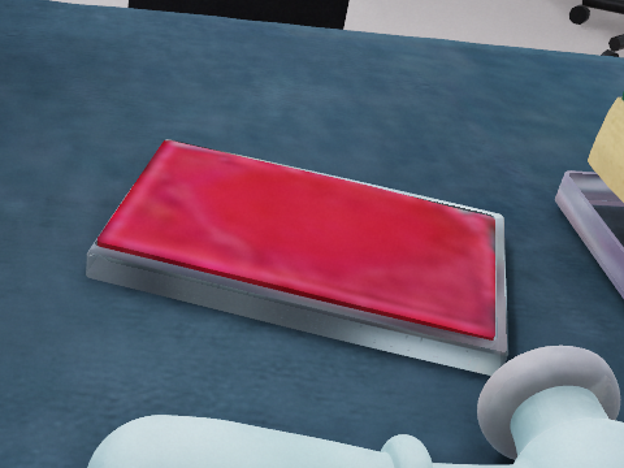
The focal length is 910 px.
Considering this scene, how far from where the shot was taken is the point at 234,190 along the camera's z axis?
0.976 ft

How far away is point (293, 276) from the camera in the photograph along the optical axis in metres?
0.263

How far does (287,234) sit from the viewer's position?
281 mm

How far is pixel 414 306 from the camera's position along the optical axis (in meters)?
0.261

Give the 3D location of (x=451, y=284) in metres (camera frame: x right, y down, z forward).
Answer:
(0.041, 0.015, 0.274)

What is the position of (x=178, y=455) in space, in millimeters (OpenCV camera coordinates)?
(-25, 42, 169)

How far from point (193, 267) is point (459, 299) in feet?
0.256

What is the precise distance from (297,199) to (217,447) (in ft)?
0.452

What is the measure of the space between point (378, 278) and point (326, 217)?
34 millimetres

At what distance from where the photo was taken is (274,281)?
0.851 ft

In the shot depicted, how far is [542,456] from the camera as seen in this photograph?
7.50 inches

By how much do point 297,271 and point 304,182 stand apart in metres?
0.053

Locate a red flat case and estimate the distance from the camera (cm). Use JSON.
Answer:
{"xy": [209, 207], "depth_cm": 28.6}

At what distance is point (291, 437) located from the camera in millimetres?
183

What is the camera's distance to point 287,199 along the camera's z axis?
29.8cm
